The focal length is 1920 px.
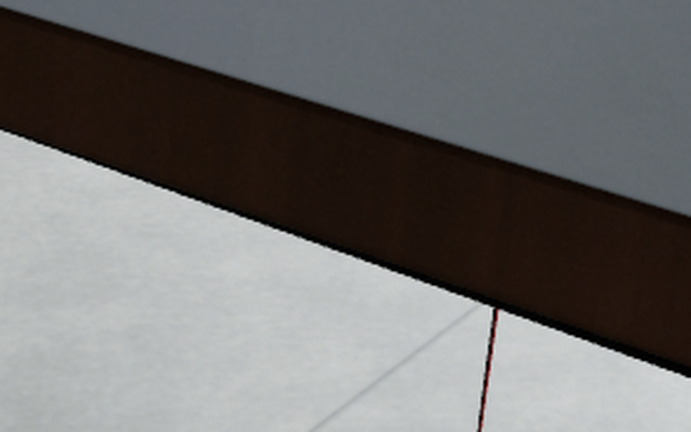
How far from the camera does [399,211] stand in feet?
1.10

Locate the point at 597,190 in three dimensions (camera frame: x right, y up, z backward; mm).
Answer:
(41, 4, -315)

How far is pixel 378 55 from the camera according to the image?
1.057ft

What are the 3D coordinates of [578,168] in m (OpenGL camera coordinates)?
(0.037, 0.008, -0.310)

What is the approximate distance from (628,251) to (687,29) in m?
0.04

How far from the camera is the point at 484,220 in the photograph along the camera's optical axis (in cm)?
32.8

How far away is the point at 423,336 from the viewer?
1773 millimetres

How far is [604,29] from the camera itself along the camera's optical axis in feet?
0.98

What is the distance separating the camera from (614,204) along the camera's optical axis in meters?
0.31

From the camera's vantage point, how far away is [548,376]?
1.73m

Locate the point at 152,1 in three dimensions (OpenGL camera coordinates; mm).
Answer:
(-35, 39, -344)

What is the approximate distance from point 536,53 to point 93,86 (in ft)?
0.32

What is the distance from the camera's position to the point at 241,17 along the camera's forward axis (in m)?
0.33

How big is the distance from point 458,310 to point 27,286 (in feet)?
1.34

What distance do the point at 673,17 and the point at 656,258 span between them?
4.2cm

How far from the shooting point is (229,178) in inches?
13.96

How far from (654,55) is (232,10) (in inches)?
3.08
